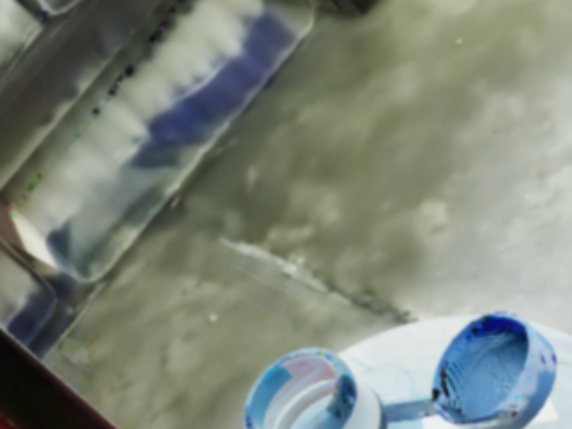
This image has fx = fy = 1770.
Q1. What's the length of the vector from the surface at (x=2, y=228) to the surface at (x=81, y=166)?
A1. 0.15m

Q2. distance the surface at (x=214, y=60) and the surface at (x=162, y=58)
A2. Approximately 0.06m.

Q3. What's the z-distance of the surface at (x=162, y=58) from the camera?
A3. Its depth is about 1.74m.

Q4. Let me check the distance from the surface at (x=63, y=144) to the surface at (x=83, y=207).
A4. Straight line: 0.07m.

